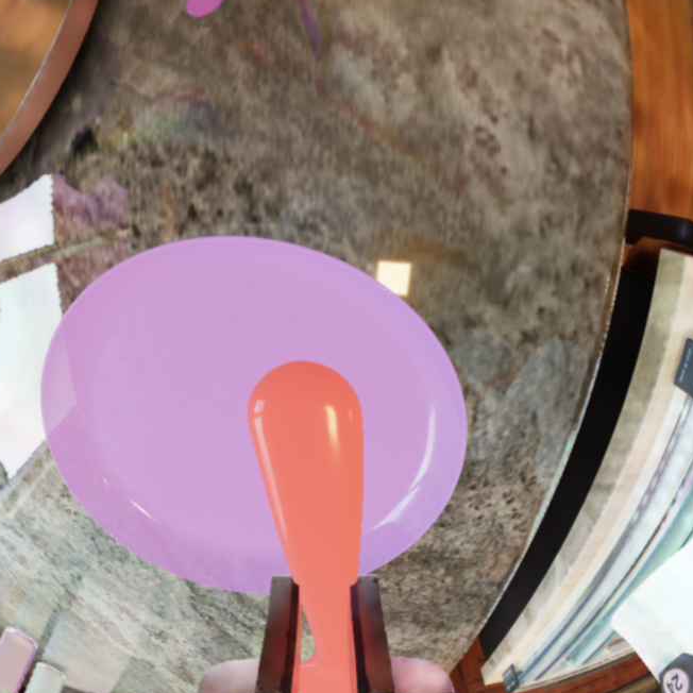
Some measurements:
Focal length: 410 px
Input: Depth order question: does the red knife located at <309, 517> come after point <691, 571> going away from the camera? Answer yes or no.
Output: No
Input: Can you tell me whether point <39, 91> or point <280, 643> is closer to the camera? Tell me briefly.
Output: Should be point <280, 643>.
Input: What is the depth value of point <11, 60>? Tell me briefly.
Output: 8.3cm or so.
Input: Which has the larger distance to the camera, point <220, 681> or point <648, 605>? Answer in a sentence.
Output: That's point <648, 605>.
Input: How far off is point <374, 587> from whoever took this picture? Tell me briefly.
Output: 8.8cm from the camera.
